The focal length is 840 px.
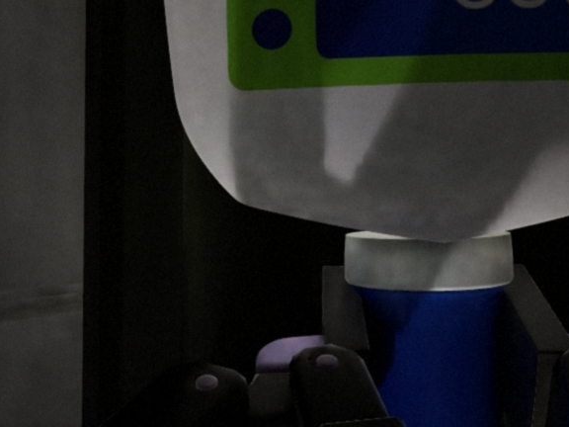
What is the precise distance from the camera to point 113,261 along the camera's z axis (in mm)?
180

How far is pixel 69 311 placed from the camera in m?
0.179

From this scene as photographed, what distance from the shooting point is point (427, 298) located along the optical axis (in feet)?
0.494

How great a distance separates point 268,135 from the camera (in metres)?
0.142

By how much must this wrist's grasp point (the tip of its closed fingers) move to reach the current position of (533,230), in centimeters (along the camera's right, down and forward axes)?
(7.4, -1.3, 16.7)

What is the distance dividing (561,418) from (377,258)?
41 mm

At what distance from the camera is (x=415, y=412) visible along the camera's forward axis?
15.2 cm

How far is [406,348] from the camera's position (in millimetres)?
152

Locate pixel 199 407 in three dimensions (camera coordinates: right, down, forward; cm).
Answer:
(-1.2, 2.7, 11.8)

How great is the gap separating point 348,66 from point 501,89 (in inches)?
0.99

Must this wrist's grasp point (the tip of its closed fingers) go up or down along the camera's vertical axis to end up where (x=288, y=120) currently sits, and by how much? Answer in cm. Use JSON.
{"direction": "up", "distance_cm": 3.6}

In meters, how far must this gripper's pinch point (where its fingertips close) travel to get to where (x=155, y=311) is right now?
0.055

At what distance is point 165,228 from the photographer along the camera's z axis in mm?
177

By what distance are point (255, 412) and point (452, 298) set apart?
0.045 metres

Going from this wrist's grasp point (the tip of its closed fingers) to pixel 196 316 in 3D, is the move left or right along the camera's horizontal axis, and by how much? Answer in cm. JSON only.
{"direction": "left", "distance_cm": 4.7}

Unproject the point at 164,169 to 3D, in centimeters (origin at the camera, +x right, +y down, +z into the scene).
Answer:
(-2.5, -0.9, 17.8)

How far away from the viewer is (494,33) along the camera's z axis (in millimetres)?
137

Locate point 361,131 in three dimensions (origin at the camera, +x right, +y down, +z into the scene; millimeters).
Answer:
(13, -13, 139)

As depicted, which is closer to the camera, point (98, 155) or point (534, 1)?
point (534, 1)

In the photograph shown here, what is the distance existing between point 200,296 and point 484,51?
0.274 feet

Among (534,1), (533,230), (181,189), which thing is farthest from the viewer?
(533,230)

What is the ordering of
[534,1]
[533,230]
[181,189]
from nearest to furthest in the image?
[534,1] → [181,189] → [533,230]

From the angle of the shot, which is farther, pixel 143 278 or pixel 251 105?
pixel 143 278

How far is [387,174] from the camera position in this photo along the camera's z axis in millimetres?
140

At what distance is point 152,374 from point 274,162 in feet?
0.199

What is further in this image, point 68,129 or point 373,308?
point 68,129

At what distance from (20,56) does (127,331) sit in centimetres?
6.0
